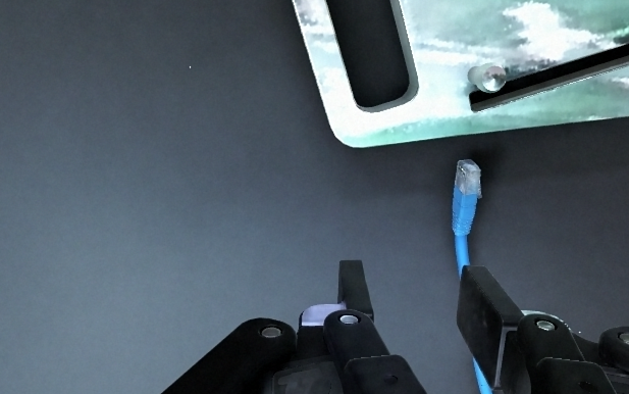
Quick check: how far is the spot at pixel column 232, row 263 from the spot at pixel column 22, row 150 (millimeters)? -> They're about 117 millimeters apart.
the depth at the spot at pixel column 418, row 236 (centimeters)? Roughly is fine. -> 28 centimeters, roughly.
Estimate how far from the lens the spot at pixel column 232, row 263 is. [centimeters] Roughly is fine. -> Close to 28 centimeters.
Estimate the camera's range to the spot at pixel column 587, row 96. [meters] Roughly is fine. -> That's 0.24 meters.
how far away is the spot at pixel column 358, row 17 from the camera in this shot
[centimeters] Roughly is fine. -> 25 centimeters.
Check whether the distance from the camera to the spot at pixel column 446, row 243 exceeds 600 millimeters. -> No.
